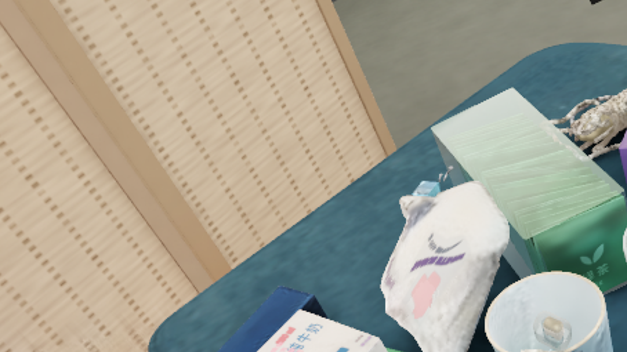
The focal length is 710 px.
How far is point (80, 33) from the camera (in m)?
1.042
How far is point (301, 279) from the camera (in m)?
0.805
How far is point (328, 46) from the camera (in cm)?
133.8
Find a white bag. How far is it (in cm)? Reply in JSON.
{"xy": [448, 257], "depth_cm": 56.8}
